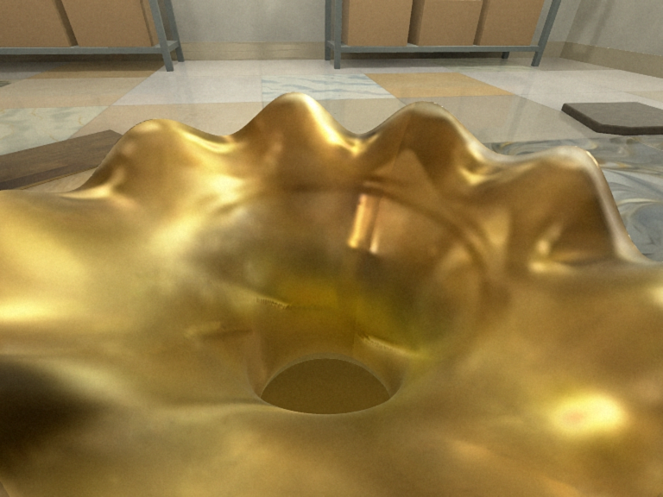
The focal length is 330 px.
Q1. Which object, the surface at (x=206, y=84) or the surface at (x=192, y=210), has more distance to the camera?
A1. the surface at (x=206, y=84)

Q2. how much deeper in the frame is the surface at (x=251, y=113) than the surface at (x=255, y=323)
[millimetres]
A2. approx. 1182 millimeters

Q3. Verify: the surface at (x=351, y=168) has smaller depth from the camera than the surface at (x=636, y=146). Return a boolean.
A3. true

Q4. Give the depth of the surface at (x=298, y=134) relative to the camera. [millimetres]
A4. approx. 101 millimeters

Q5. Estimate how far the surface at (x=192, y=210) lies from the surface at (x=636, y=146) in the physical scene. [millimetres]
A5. approx. 1428 millimeters

